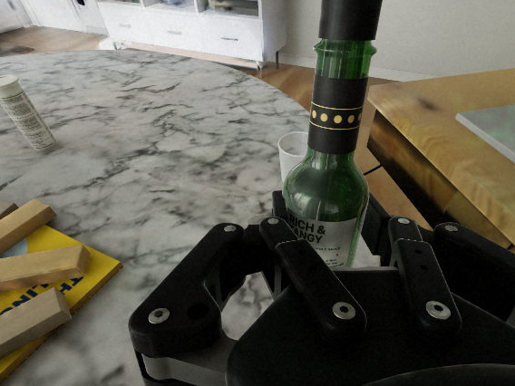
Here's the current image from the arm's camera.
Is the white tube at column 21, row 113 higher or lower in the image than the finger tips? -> higher
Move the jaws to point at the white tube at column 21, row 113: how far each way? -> left 332 millimeters, then up 20 millimeters
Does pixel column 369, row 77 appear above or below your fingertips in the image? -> above
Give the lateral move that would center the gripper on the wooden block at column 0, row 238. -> left 273 millimeters
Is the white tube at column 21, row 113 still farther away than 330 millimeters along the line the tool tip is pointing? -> no
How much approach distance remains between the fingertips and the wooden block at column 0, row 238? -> 70 millimeters
